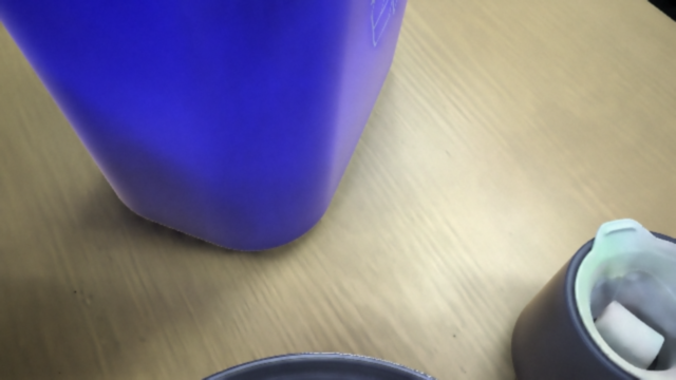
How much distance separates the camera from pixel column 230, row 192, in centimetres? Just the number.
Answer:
30.7
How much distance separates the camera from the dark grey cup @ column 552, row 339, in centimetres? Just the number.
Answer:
29.1
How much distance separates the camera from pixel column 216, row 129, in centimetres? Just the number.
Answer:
26.1
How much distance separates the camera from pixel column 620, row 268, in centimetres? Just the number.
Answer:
30.3
